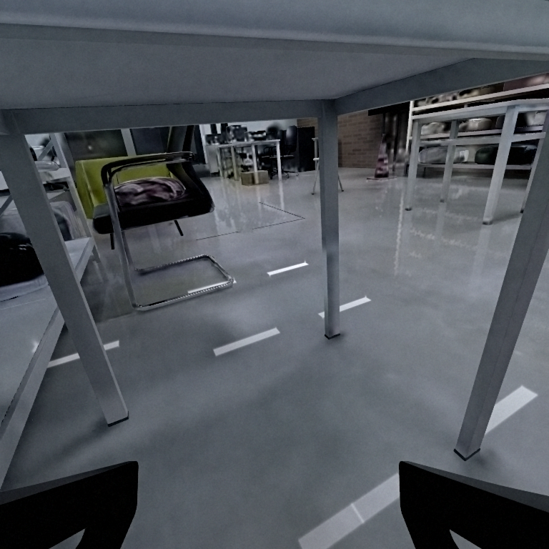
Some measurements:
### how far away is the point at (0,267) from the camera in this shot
1083 mm

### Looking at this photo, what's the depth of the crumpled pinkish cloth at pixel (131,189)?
1247 mm

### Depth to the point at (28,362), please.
758 mm

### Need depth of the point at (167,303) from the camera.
1366 mm

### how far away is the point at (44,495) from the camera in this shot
52 mm

